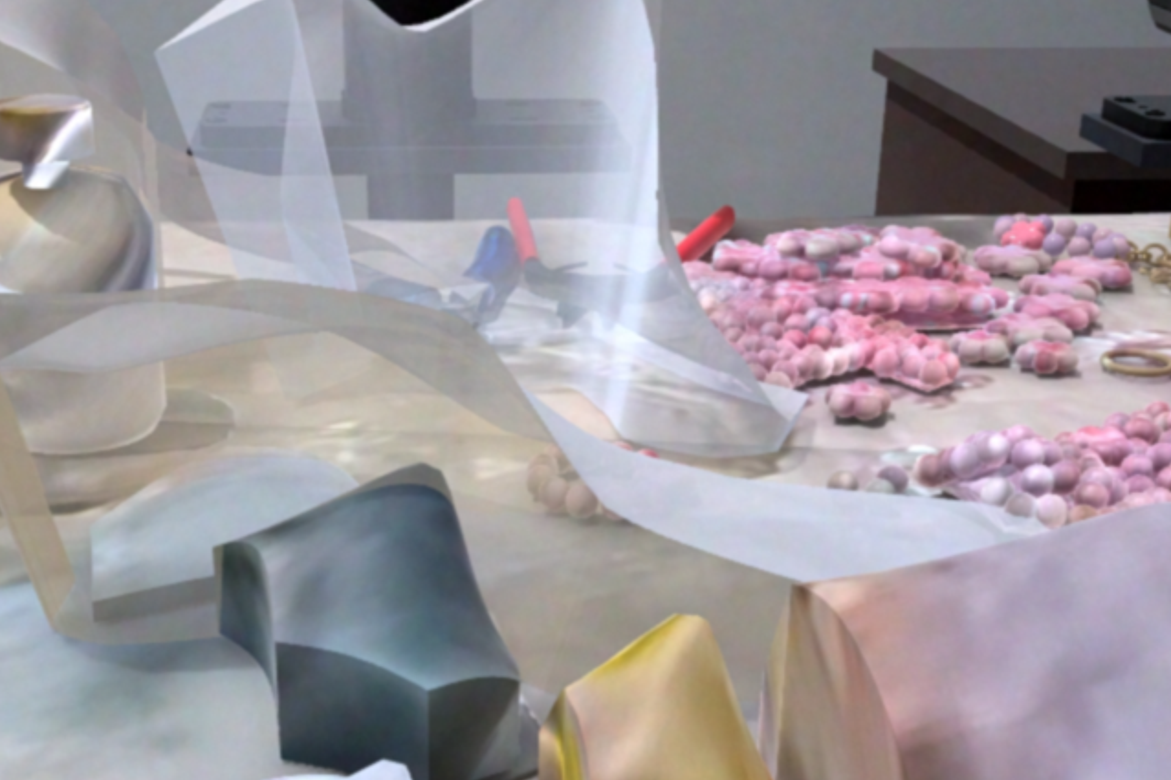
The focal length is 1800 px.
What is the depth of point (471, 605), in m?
0.345
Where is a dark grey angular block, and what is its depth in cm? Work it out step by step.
Position in the image: (301, 594)
Endpoints: (273, 692), (487, 610)
Apparent size = √((487 − 273)² + (692 − 610)²) = 229 px
Physical size ≈ 4.4 cm
Distance = focal length × physical size ÷ apparent size = 1800 × 4.4 ÷ 229 = 34.6 cm
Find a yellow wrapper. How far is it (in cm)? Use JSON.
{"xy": [691, 769], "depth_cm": 29.1}
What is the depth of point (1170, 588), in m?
0.271
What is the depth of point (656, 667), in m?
0.306
